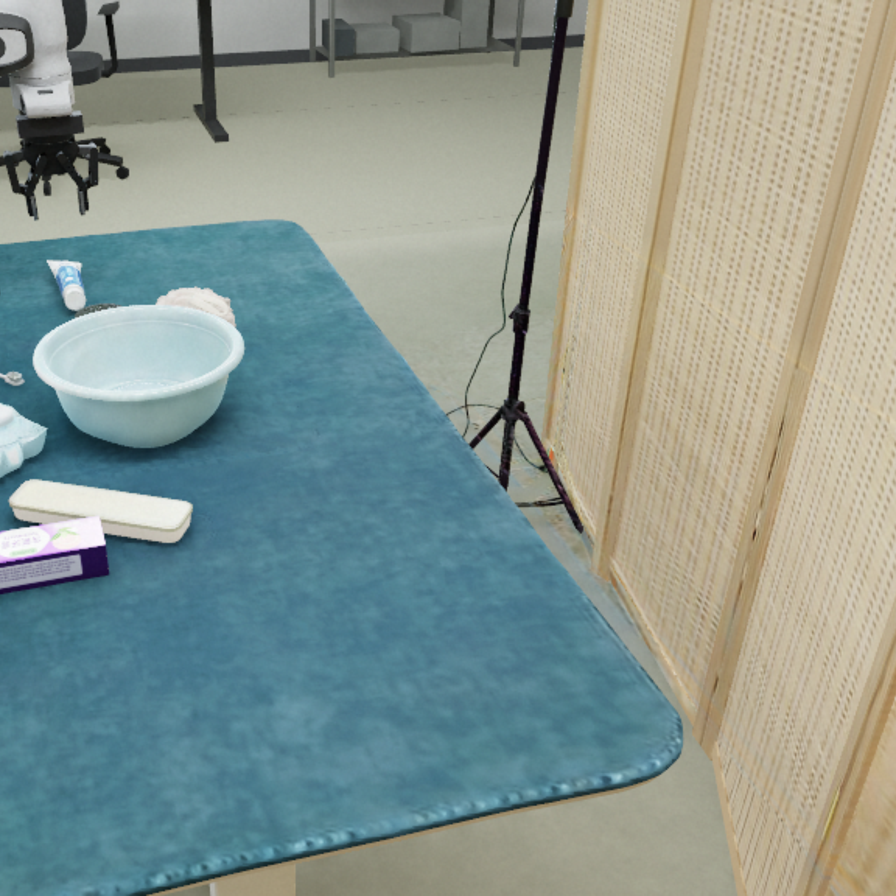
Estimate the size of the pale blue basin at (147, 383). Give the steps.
Actual size ~ 22.2 cm
Opposite edges: (40, 376), (228, 376)
Size in the image = 228 - 40 = 188 px
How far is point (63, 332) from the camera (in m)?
1.366
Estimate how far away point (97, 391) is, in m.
1.220
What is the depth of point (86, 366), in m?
1.401
